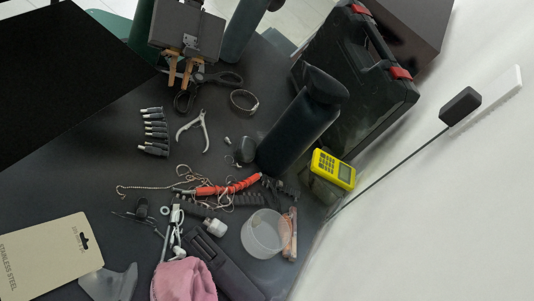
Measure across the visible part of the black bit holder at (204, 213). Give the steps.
Real size ≈ 9.0 cm
Opposite edges: (172, 199), (221, 217)
Size in pixels = √((221 − 172)² + (217 − 199)²) = 52 px
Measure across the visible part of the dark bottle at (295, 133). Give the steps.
Real size ≈ 8.0 cm
Opposite edges: (278, 119), (310, 145)
Size in pixels = √((310 − 278)² + (145 − 119)²) = 41 px
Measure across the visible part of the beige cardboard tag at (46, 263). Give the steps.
Real size ≈ 9.4 cm
Opposite edges: (36, 225), (54, 288)
Size in pixels = √((54 − 36)² + (288 − 225)²) = 66 px
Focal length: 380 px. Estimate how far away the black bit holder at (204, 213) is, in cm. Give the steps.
Depth = focal length × real size / size in pixels = 380 × 9.0 / 52 = 65.8 cm
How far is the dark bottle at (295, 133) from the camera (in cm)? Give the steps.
Depth = focal length × real size / size in pixels = 380 × 8.0 / 41 = 74.1 cm
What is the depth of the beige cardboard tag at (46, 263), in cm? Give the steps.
Depth = focal length × real size / size in pixels = 380 × 9.4 / 66 = 54.1 cm
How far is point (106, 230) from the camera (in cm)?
57.3
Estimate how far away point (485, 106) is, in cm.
51.3
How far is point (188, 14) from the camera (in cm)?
74.3
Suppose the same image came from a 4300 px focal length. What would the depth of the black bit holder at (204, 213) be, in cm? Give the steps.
Depth = focal length × real size / size in pixels = 4300 × 9.0 / 52 = 744.2 cm
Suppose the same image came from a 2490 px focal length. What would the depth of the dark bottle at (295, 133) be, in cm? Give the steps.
Depth = focal length × real size / size in pixels = 2490 × 8.0 / 41 = 485.9 cm
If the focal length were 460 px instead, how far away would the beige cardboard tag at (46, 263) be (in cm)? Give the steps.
Depth = focal length × real size / size in pixels = 460 × 9.4 / 66 = 65.5 cm
